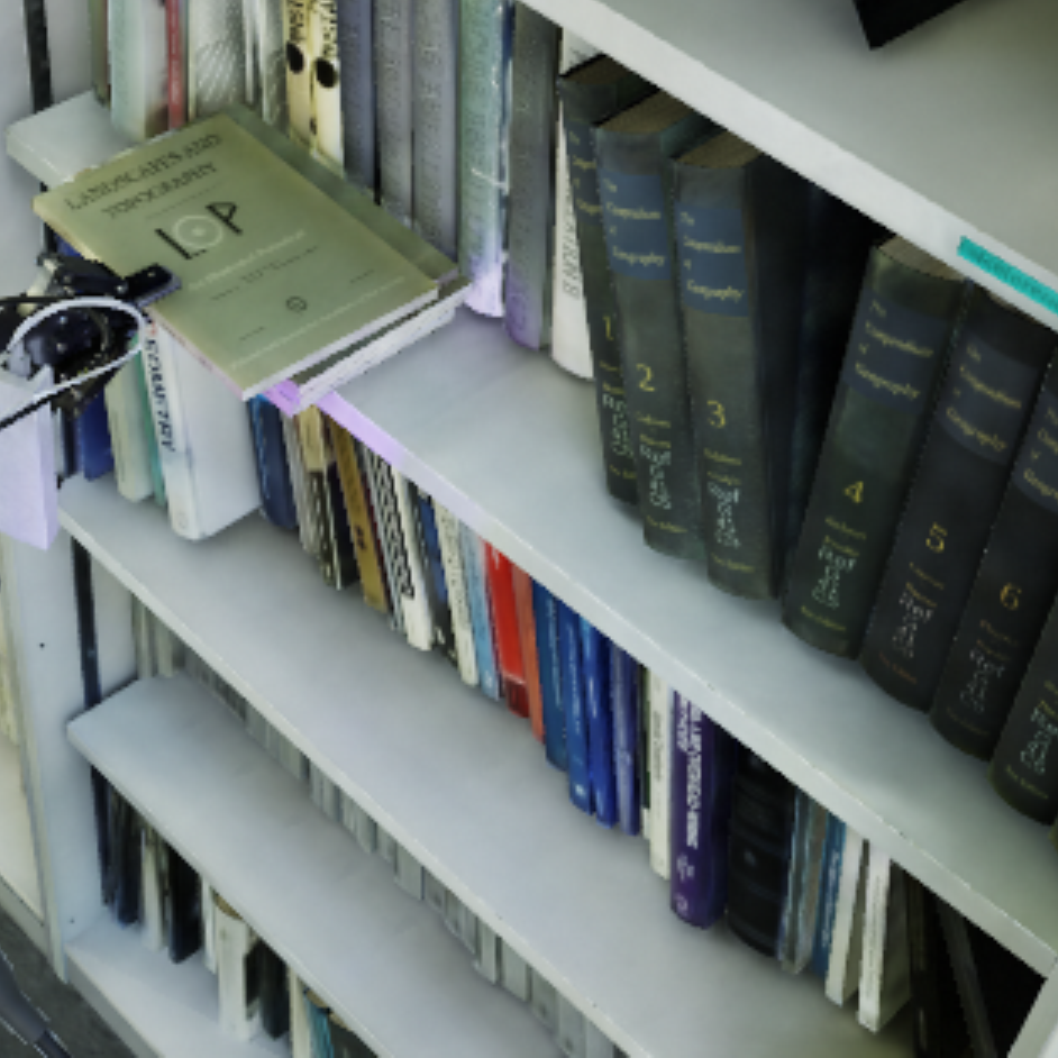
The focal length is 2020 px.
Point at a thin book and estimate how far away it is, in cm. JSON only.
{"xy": [257, 254], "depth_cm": 135.2}
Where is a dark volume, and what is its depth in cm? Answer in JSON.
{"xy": [904, 318], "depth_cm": 102.6}
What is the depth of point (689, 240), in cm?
110.4
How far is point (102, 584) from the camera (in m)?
1.955
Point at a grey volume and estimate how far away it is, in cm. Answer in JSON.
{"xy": [392, 203], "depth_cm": 142.9}
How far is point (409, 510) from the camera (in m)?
1.612
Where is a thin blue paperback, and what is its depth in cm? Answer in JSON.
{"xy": [598, 716], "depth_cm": 150.4}
